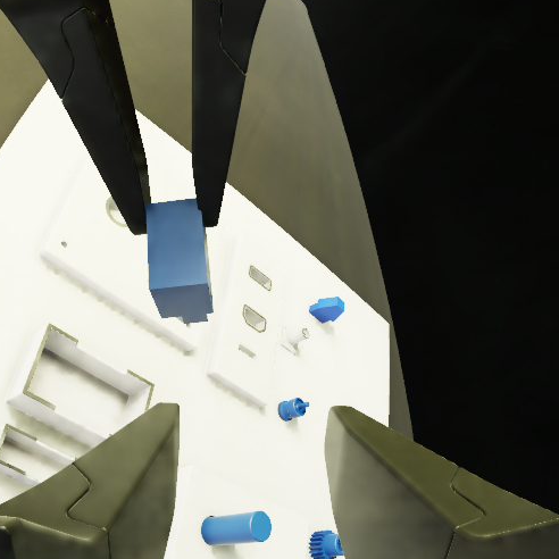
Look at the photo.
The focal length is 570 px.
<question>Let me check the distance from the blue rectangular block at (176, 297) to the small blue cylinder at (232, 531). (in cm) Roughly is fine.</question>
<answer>~19 cm</answer>
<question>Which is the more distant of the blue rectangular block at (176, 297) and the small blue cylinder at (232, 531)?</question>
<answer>the small blue cylinder</answer>
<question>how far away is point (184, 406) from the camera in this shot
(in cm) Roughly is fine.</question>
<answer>~32 cm</answer>
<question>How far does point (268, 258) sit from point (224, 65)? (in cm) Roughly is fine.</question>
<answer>~32 cm</answer>
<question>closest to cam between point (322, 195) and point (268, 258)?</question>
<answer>point (268, 258)</answer>
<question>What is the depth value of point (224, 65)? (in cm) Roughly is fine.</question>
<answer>~11 cm</answer>
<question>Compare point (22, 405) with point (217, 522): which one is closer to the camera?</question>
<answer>point (22, 405)</answer>
